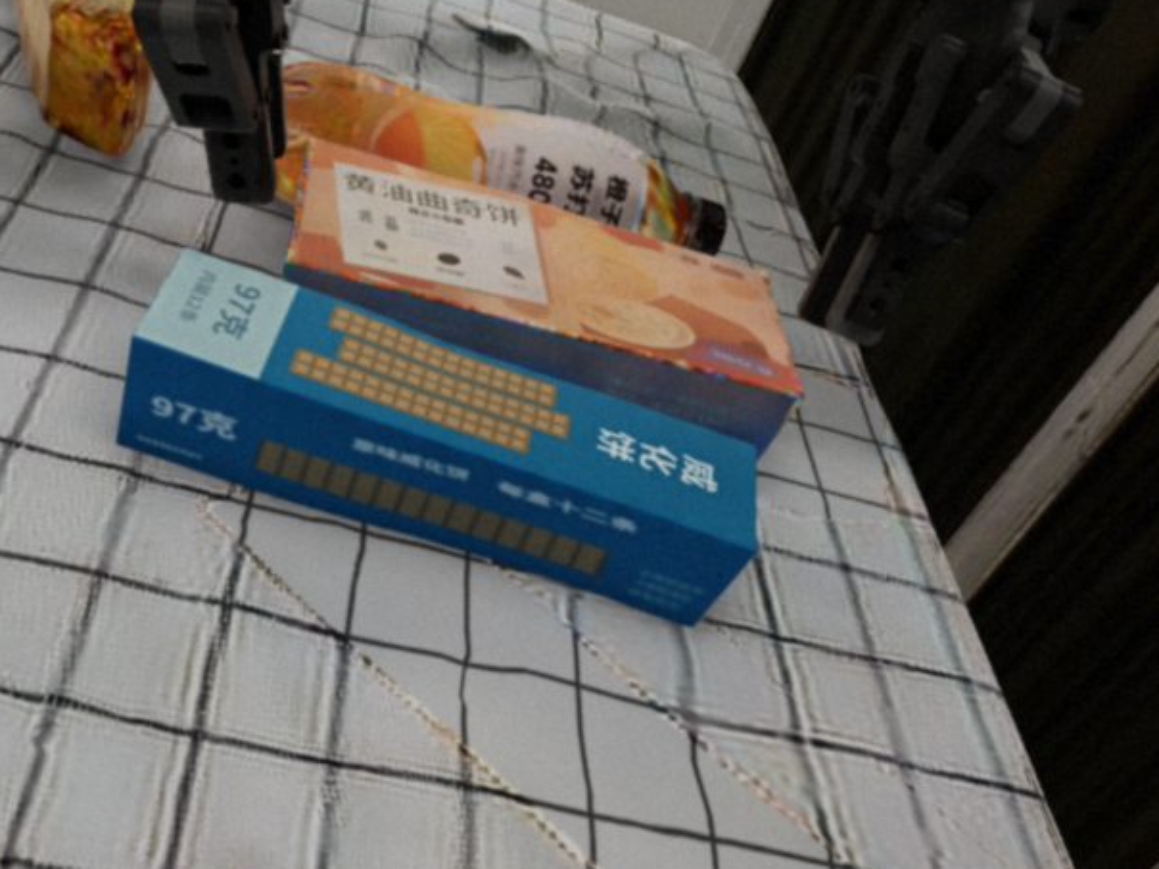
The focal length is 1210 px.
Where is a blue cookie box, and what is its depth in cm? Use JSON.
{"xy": [298, 359], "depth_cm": 37.3}
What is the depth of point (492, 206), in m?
0.48
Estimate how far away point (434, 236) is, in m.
0.45
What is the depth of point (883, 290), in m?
0.45
